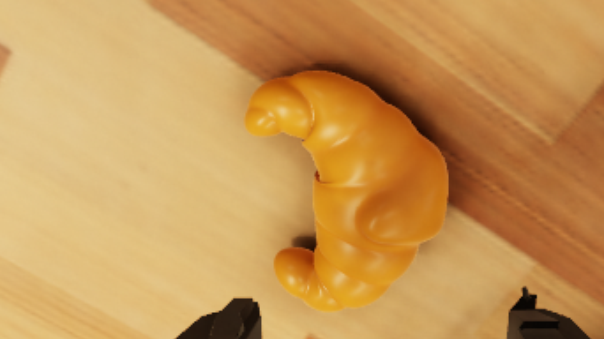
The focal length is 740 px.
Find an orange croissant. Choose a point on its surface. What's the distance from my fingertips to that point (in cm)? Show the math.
Where the fingertips would meet: pixel (385, 333), depth ≈ 15.2 cm
Orange croissant: pixel (362, 168), depth ≈ 17.7 cm
Ahead = object depth - fingertip depth = 17.7 - 15.2 = 2.5 cm
Right of the fingertips ≈ -0.6 cm
Down from the fingertips ≈ -3.6 cm
Total distance = √(ahead² + right² + down²) = √(2.5² + (-0.6)² + (-3.6)²) = 4.4 cm
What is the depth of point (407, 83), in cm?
18.8
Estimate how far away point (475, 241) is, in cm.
20.8
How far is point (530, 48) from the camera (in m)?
0.183
